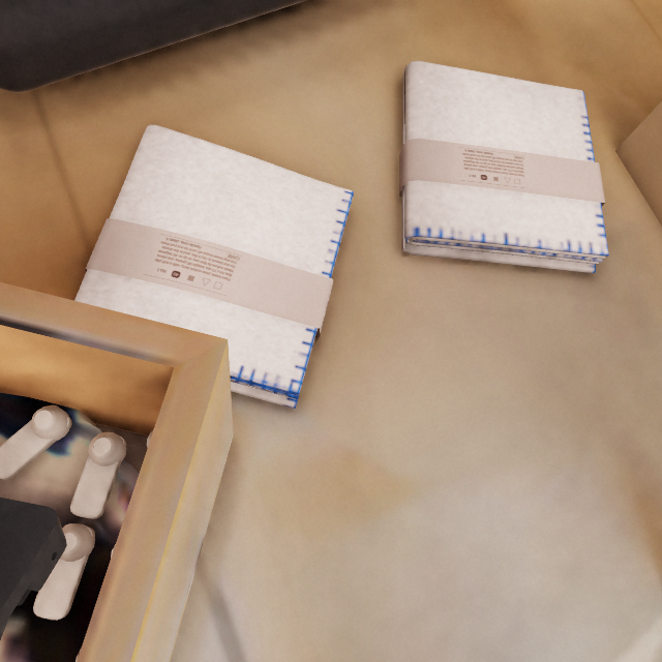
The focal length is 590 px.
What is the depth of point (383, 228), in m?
0.49
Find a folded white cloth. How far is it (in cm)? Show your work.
Pixel: (190, 211)
Edge pixels: (103, 226), (327, 303)
Size in pixels = sqrt((327 - 103)^2 + (303 - 226)^2) = 237 px
Physical size ≈ 17.0 cm
Distance from the camera = focal length * physical size / size in pixels = 590 * 17.0 / 237 = 42.3 cm
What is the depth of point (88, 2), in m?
0.38
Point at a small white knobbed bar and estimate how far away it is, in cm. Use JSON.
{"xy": [100, 460], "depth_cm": 32.0}
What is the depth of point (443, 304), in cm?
47.1
